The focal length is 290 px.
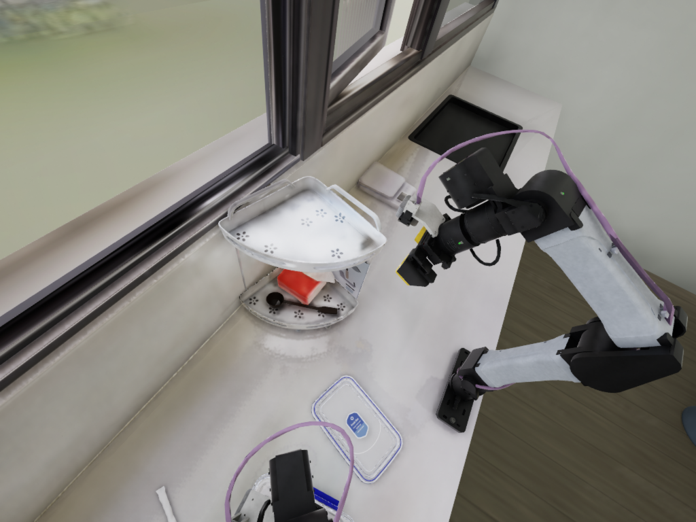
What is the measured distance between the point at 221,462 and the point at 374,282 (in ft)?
1.860

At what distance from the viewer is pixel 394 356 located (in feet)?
2.520

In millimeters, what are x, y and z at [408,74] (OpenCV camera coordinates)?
(209, -648, 1012)

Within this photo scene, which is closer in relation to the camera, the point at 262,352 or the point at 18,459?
the point at 18,459

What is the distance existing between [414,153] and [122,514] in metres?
1.425

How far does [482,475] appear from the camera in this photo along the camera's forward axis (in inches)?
53.00

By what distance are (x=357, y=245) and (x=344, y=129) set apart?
0.384 metres

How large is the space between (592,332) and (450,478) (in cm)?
44.2

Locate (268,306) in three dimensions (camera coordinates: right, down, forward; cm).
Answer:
(-20.9, 12.1, 76.9)

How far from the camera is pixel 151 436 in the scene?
58.8cm

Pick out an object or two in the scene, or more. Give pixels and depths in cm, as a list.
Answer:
- black long scoop (271, 299): 77.9 cm
- red tissue pack (298, 282): 76.9 cm
- clear container lid (378, 433): 64.9 cm
- white corner shelf (298, 216): 59.8 cm
- white flat box (373, 183): 110.3 cm

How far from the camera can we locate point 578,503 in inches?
53.01

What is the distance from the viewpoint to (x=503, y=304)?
3.040 feet

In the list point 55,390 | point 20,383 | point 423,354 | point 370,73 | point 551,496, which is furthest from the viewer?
point 551,496

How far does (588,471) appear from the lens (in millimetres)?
1433

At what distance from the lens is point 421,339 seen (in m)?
0.809

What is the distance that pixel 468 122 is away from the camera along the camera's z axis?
5.429ft

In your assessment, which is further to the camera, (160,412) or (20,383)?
(160,412)
